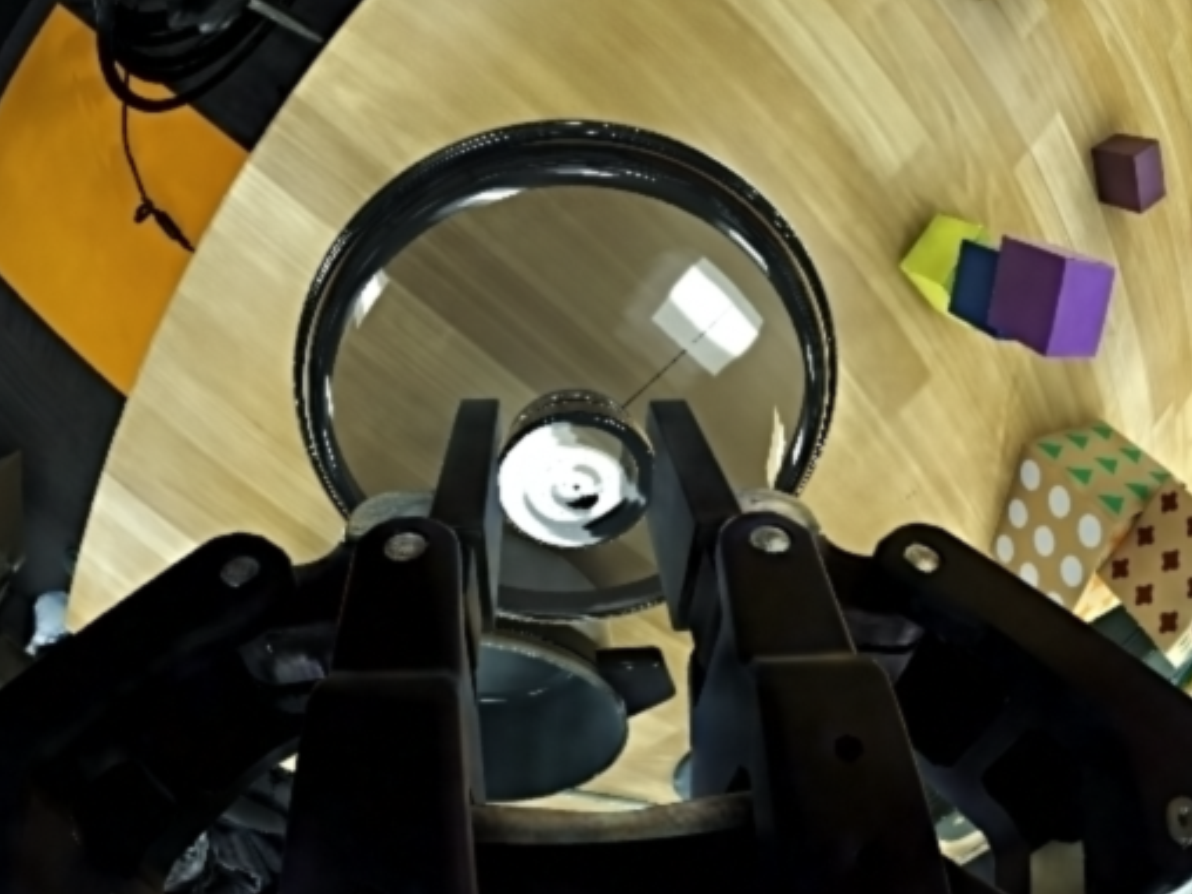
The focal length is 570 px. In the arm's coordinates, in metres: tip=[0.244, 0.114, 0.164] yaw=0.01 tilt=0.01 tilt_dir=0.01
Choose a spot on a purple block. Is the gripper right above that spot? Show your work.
Purple block: at (1028, 285)
Where the gripper would land: (559, 315)
Offset right in the picture ≈ 0.116 m
Offset up in the picture ≈ 0.033 m
Picture right, in the arm's axes = (cos(yaw), sin(yaw)) = (cos(0.01), sin(0.01)) = (1.000, 0.010)
Picture up, in the arm's axes = (-sin(yaw), cos(yaw)) = (-0.010, 1.000)
Move = offset right × picture right + offset up × picture up = 0.116 × (1.000, 0.010) + 0.033 × (-0.010, 1.000) = (0.116, 0.034) m
Goal = tip + move = (0.244, 0.114) + (0.116, 0.034) = (0.360, 0.148) m
Length of the move = √(0.116² + 0.034²) = 0.121 m
Lined up (within 0.02 m)? 0.121 ≥ 0.02, so no
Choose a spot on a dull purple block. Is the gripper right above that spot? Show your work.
Dull purple block: at (1132, 186)
Where the gripper would land: (559, 315)
Offset right in the picture ≈ 0.230 m
Offset up in the picture ≈ 0.074 m
Picture right, in the arm's axes = (cos(yaw), sin(yaw)) = (cos(0.01), sin(0.01)) = (1.000, 0.010)
Picture up, in the arm's axes = (-sin(yaw), cos(yaw)) = (-0.010, 1.000)
Move = offset right × picture right + offset up × picture up = 0.230 × (1.000, 0.010) + 0.074 × (-0.010, 1.000) = (0.229, 0.076) m
Goal = tip + move = (0.244, 0.114) + (0.229, 0.076) = (0.473, 0.190) m
Length of the move = √(0.229² + 0.076²) = 0.241 m
Lined up (within 0.02 m)? 0.241 ≥ 0.02, so no
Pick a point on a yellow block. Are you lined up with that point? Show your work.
Yellow block: at (937, 249)
Where the gripper would land: (559, 315)
Offset right in the picture ≈ 0.125 m
Offset up in the picture ≈ 0.031 m
Picture right, in the arm's axes = (cos(yaw), sin(yaw)) = (cos(0.01), sin(0.01)) = (1.000, 0.010)
Picture up, in the arm's axes = (-sin(yaw), cos(yaw)) = (-0.010, 1.000)
Move = offset right × picture right + offset up × picture up = 0.125 × (1.000, 0.010) + 0.031 × (-0.010, 1.000) = (0.125, 0.032) m
Goal = tip + move = (0.244, 0.114) + (0.125, 0.032) = (0.369, 0.146) m
Length of the move = √(0.125² + 0.032²) = 0.129 m
Lined up (within 0.02 m)? 0.129 ≥ 0.02, so no
